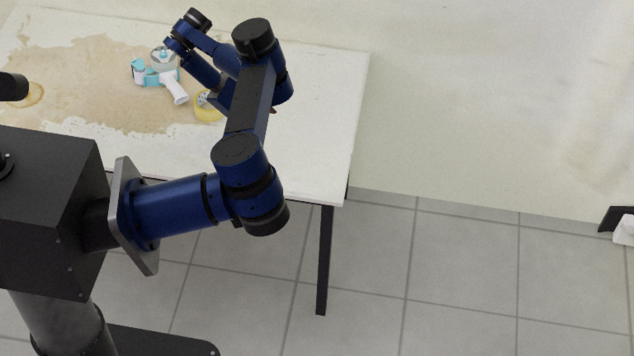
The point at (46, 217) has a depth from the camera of 4.2 ft.
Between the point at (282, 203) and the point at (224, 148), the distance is 0.5 ft.
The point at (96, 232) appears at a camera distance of 4.5 ft.
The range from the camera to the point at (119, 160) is 4.5 ft.
